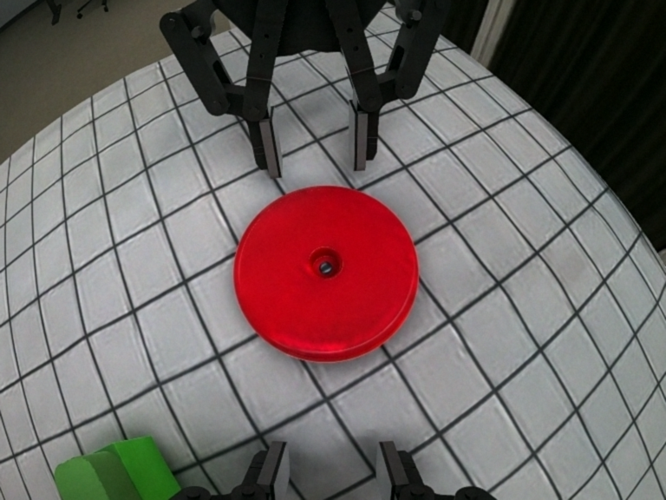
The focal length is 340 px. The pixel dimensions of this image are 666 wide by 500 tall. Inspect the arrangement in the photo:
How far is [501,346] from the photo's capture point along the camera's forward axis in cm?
16.4

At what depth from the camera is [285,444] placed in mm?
130

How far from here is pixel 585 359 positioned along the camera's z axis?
0.16 m

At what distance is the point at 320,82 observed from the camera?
0.795ft

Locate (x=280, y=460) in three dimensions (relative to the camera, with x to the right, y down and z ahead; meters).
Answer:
(-0.021, 0.085, 0.116)

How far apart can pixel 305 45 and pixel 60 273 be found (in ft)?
0.70

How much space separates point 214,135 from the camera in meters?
0.22

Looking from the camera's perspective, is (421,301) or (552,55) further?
(552,55)

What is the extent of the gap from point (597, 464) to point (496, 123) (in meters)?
0.25

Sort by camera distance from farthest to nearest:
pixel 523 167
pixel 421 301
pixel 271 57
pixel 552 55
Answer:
pixel 552 55
pixel 523 167
pixel 421 301
pixel 271 57

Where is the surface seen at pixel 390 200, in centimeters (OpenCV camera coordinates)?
(3.5, -3.0, 20.1)

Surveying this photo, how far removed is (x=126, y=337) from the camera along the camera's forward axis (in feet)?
0.54

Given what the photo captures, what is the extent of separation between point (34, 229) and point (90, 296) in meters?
0.10

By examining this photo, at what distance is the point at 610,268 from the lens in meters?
0.18

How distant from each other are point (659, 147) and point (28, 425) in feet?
2.35

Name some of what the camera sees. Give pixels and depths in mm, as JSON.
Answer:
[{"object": "red round disc", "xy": [356, 295], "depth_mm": 162}]

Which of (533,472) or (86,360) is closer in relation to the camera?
(533,472)

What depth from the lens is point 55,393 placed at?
14.8 centimetres
